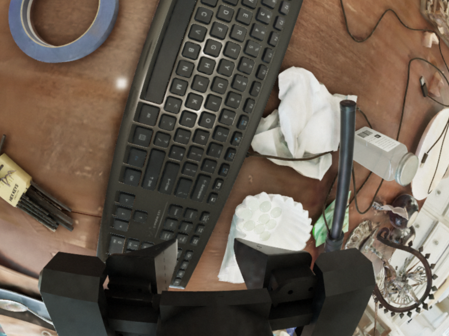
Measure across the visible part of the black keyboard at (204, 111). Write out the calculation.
True size ≈ 13.9 cm
Endpoints: (130, 86), (256, 130)
Apparent size = √((256 - 130)² + (130 - 86)²) = 133 px
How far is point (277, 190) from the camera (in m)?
0.333
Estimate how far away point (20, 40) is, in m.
0.176
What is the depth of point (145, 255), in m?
0.130
